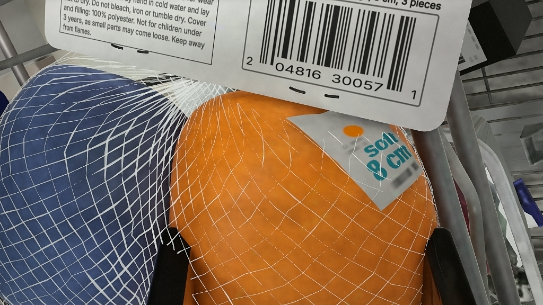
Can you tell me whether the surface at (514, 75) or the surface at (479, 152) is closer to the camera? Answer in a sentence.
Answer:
The surface at (479, 152) is closest.
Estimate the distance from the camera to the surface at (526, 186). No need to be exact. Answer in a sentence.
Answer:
It's 0.77 m away.
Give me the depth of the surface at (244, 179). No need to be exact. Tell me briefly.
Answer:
Roughly 0.12 m.
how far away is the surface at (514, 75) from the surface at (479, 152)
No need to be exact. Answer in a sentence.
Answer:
The distance is about 0.76 m.
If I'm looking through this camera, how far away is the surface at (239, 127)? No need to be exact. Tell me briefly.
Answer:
About 0.12 m from the camera.
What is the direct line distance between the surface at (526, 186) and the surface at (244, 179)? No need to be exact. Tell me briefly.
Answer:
0.74 m
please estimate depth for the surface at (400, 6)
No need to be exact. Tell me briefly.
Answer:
Looks like 0.11 m.
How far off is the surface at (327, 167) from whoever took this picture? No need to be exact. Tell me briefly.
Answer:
About 0.12 m.
